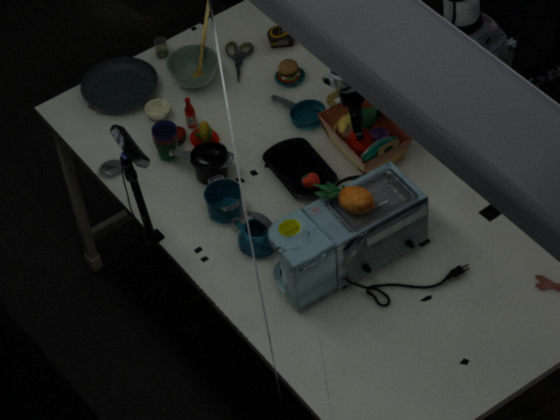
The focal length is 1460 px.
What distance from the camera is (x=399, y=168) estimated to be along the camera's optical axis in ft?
14.616

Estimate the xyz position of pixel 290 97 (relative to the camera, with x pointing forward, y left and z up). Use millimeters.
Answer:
(4714, -34, 364)

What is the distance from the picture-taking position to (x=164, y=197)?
4.452 metres

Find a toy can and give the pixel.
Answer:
[162,48]

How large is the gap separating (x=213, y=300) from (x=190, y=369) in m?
0.856

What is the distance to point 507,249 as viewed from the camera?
419.7 centimetres

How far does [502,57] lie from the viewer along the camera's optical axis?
390.0 cm

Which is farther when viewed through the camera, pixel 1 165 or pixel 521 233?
pixel 1 165

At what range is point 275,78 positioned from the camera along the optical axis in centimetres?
476.5

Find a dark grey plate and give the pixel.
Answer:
(114, 85)

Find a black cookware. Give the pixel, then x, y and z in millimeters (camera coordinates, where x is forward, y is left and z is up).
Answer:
[210,153], at (4433, 212, 172)

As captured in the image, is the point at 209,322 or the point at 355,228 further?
the point at 209,322

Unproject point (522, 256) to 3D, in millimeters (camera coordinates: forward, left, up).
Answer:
(4174, -694, -133)

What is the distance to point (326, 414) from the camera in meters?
3.857

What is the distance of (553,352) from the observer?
393.3cm

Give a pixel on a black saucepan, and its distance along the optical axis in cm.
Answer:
(216, 170), 442.1 cm

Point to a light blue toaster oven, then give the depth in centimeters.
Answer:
(341, 254), 401.9 centimeters

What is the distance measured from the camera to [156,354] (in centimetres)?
501.2

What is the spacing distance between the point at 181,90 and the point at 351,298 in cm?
106.2

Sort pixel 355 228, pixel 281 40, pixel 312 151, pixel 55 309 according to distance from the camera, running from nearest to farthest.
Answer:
pixel 355 228 → pixel 312 151 → pixel 281 40 → pixel 55 309

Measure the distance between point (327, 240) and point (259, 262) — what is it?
1.047 feet

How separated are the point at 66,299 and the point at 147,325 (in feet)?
1.089
